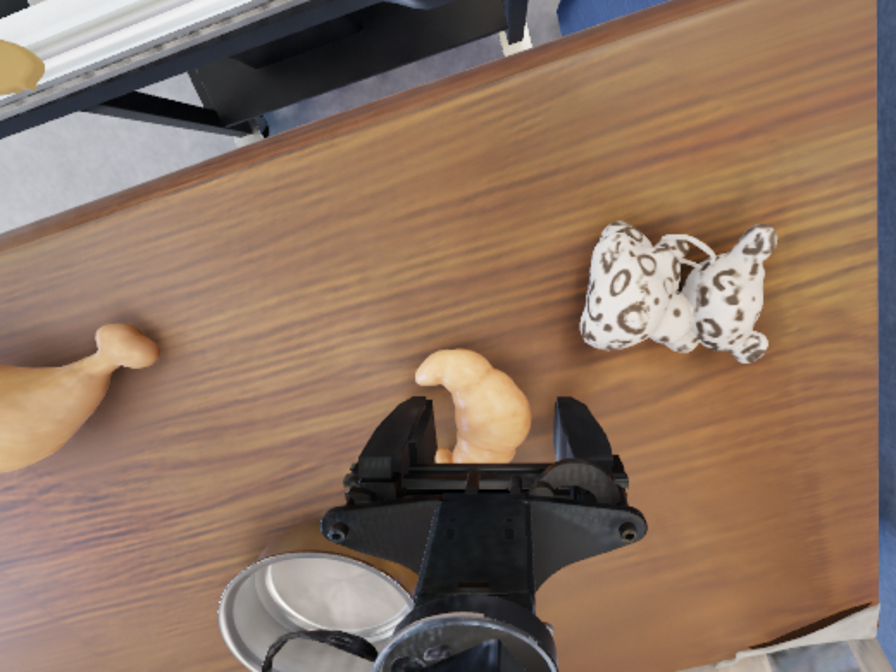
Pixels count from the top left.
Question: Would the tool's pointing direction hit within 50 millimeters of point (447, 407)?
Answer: Yes.

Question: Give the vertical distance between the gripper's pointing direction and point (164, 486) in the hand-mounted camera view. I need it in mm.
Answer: Down by 42 millimeters.

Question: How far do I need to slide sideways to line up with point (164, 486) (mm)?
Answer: Left by 167 millimeters.

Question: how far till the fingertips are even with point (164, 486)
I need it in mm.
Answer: About 10 millimeters.

